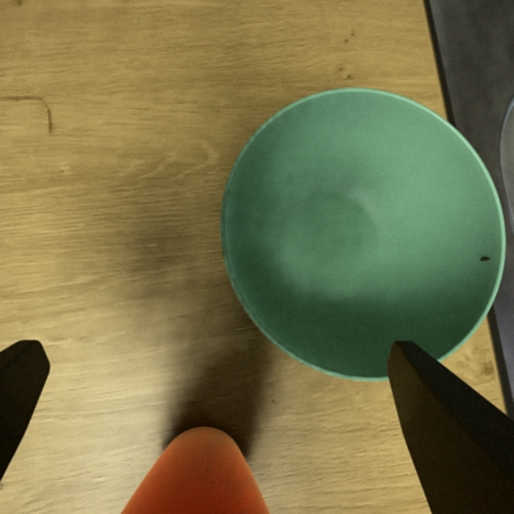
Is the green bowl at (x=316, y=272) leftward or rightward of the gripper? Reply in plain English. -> With the gripper as reference, the green bowl sits to the right.
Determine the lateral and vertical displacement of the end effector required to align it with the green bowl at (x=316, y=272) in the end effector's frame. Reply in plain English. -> In gripper coordinates, pointing the fingers straight at the green bowl at (x=316, y=272) calls for a shift of 50 mm to the right and 60 mm down.
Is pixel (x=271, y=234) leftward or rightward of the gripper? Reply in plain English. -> With the gripper as reference, pixel (x=271, y=234) sits to the right.
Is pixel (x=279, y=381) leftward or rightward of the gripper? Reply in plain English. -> With the gripper as reference, pixel (x=279, y=381) sits to the right.
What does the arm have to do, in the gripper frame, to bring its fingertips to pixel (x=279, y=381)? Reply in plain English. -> The hand-frame displacement from the fingertips to pixel (x=279, y=381) is 25 mm to the right, 119 mm down and 90 mm forward.
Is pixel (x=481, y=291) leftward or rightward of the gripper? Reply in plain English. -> With the gripper as reference, pixel (x=481, y=291) sits to the right.
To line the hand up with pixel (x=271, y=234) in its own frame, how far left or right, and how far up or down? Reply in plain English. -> The sideways and vertical offset from the gripper's axis to pixel (x=271, y=234) is 19 mm to the right and 37 mm down.
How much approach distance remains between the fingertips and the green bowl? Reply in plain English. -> For the fingertips to be even with the green bowl, the arm must advance 131 mm.
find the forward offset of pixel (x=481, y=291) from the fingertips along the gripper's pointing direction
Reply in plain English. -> Depth-wise, along the approach, pixel (x=481, y=291) lies in front of the fingers by 83 mm.
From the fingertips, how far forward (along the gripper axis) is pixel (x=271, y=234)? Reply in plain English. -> Pixel (x=271, y=234) lies ahead of the gripper tips, along the gripper axis, by 141 mm.
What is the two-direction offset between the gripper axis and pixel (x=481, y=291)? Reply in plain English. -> In the gripper's frame, pointing the fingers straight at pixel (x=481, y=291) calls for a shift of 127 mm to the right and 41 mm down.
